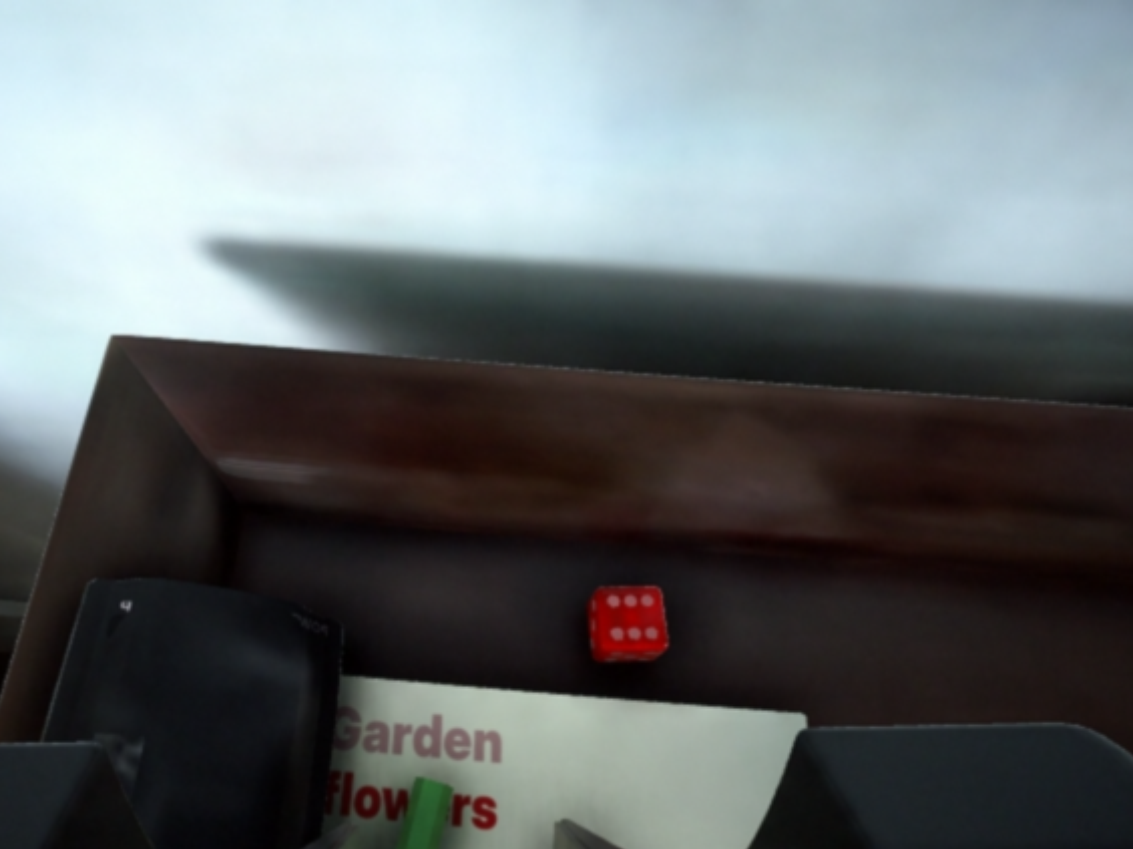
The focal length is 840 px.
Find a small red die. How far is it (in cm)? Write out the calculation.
Position in the image: (641, 633)
Opposite edges: (588, 625), (664, 621)
Apparent size = √((664 − 588)² + (625 − 621)²) = 76 px
Actual size ≈ 1.6 cm
Depth = focal length × actual size ÷ apparent size = 840 × 1.6 ÷ 76 = 17.7 cm
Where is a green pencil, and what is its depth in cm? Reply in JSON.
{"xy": [424, 809], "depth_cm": 16.1}
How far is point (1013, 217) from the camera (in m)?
0.18
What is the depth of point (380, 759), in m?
0.17
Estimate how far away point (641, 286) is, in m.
0.22
